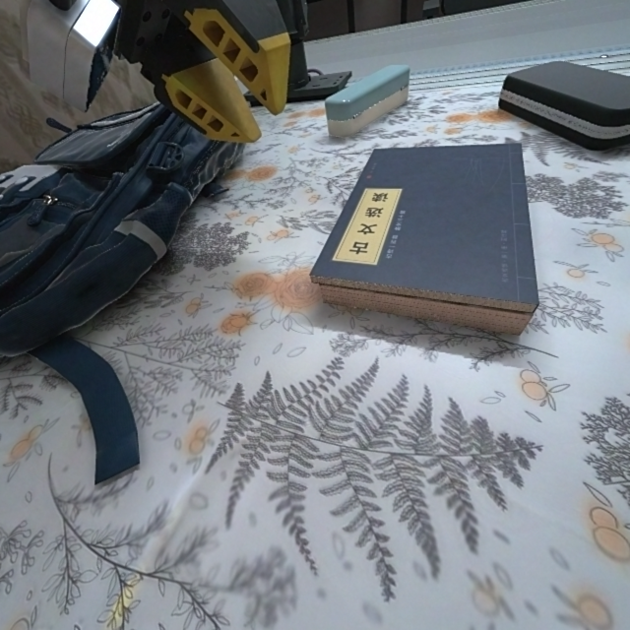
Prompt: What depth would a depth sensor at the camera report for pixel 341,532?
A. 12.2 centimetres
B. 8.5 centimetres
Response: A. 12.2 centimetres

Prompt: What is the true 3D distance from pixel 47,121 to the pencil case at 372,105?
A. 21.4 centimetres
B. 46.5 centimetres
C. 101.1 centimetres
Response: B. 46.5 centimetres

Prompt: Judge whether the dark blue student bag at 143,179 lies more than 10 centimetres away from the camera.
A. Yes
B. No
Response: A. Yes

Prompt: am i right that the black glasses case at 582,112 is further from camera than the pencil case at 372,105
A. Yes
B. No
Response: B. No

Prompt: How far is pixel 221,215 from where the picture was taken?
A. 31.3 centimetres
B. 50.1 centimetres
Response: A. 31.3 centimetres

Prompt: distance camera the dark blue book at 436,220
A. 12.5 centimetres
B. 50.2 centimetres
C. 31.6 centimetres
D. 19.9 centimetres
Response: D. 19.9 centimetres

